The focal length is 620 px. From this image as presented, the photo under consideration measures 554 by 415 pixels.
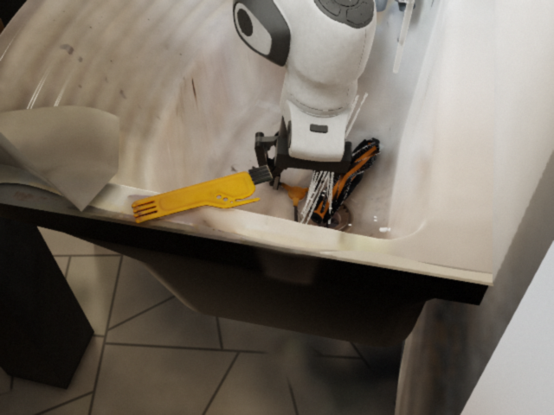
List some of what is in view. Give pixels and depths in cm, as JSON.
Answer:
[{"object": "side brush", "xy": [295, 196], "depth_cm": 92.6}]

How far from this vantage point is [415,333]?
1.07 m

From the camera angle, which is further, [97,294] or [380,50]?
[97,294]

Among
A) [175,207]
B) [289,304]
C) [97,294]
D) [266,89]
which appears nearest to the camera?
[175,207]

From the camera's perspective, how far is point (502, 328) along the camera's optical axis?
0.42 metres

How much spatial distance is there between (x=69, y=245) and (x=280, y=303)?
1.03m

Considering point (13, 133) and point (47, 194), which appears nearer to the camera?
point (47, 194)

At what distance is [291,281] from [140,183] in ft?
0.64

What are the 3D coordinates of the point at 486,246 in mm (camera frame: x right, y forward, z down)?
(167, 500, 32)

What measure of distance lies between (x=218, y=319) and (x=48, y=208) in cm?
92.9

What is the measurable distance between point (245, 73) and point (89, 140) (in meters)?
0.43

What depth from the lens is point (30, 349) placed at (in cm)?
119.1

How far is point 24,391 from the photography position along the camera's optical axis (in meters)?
1.33

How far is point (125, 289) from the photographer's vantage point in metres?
1.48

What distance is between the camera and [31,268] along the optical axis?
43.78 inches

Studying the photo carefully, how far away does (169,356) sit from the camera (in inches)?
54.01

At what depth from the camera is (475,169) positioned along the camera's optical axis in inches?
21.76

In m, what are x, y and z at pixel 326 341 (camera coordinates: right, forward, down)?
(0.110, 1.383, 0.298)
